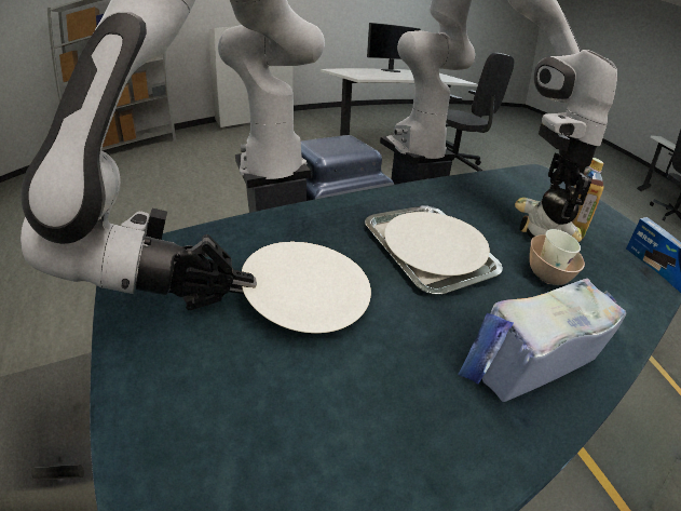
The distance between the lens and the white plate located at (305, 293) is 0.53 m.
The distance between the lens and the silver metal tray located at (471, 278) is 0.59 m.
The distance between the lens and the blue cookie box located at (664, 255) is 0.60 m.
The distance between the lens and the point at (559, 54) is 0.58 m.
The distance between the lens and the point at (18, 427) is 0.85 m.
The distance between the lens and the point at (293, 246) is 0.60 m.
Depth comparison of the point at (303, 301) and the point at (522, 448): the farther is the point at (303, 301).
